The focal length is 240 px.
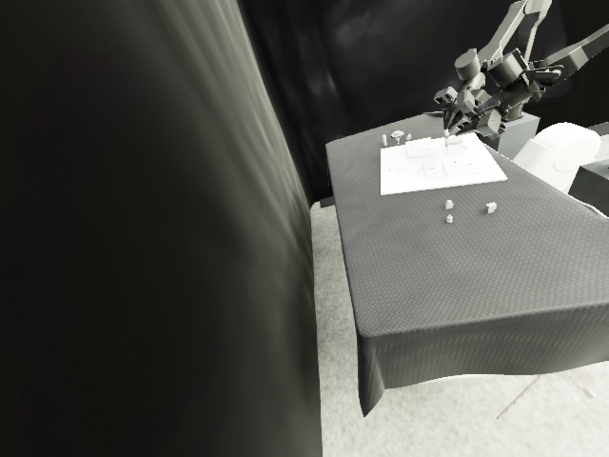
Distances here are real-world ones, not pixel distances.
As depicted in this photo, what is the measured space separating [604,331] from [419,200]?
1.640 ft

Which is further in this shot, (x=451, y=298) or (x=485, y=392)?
(x=485, y=392)

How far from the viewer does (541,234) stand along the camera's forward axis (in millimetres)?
587

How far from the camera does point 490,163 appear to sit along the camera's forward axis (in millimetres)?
839

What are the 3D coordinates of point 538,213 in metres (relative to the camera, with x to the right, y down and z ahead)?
(0.616, -0.039, 0.635)

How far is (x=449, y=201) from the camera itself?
2.398 feet

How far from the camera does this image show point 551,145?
845 mm

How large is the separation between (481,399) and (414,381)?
2.000 feet

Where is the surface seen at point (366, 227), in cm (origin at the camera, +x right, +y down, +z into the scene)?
(20.6, -0.5, 79.4)

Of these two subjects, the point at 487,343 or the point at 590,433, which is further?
the point at 590,433

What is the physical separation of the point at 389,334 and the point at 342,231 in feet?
1.202

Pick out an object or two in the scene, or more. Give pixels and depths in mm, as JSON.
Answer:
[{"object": "white task board", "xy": [461, 169], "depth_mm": 846}]

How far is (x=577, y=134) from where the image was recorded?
80.2cm

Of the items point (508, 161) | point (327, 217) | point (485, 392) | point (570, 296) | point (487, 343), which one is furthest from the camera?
point (327, 217)

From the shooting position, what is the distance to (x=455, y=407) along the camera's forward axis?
3.250 feet

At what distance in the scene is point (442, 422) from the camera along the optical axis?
0.968 metres

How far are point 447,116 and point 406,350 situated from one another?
2.504ft

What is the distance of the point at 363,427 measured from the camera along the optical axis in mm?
1031
